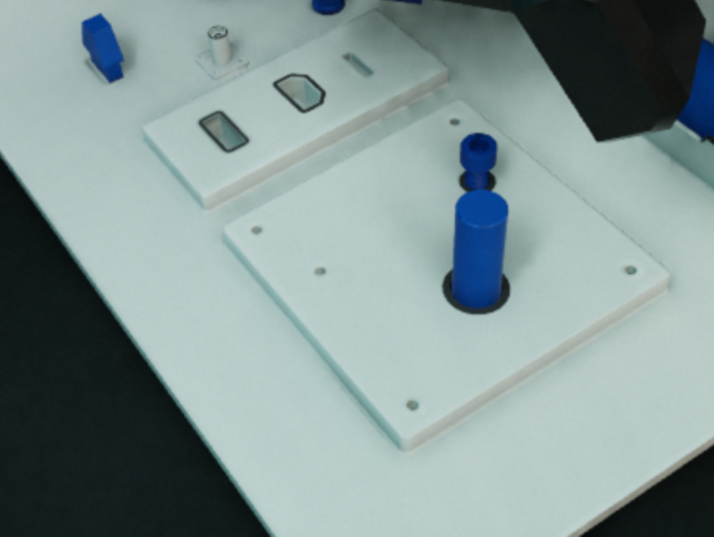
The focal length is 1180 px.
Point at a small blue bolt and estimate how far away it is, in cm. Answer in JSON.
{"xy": [475, 175], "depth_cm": 42.2}
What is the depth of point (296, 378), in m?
0.394
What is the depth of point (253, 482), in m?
0.370
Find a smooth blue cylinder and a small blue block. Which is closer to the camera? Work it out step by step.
Smooth blue cylinder: pixel (470, 251), depth ≈ 37.3 cm
Small blue block: pixel (102, 55), depth ≈ 49.5 cm
Depths: 37.3 < 49.5
Answer: smooth blue cylinder
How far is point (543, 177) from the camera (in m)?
0.426
